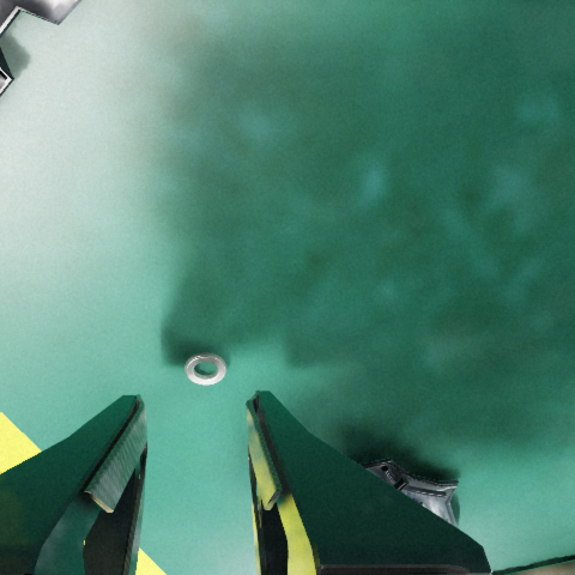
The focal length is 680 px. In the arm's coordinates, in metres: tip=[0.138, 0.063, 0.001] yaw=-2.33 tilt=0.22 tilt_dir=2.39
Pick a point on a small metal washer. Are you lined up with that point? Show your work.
Small metal washer: at (215, 357)
Where the gripper would land: (203, 363)
Offset right in the picture ≈ 0.003 m
Offset up in the picture ≈ 0.004 m
Picture right, in the arm's axes = (cos(yaw), sin(yaw)) = (cos(-2.33), sin(-2.33)) = (-0.688, -0.725)
Picture up, in the arm's axes = (-sin(yaw), cos(yaw)) = (0.725, -0.688)
Move = offset right × picture right + offset up × picture up = 0.003 × (-0.688, -0.725) + 0.004 × (0.725, -0.688) = (0.001, -0.005) m
New position = tip + move = (0.138, 0.063) + (0.001, -0.005) = (0.139, 0.058) m
Length of the move = √(0.001² + (-0.005)²) = 0.005 m
Lined up (within 0.02 m)? 0.005 < 0.02, so yes
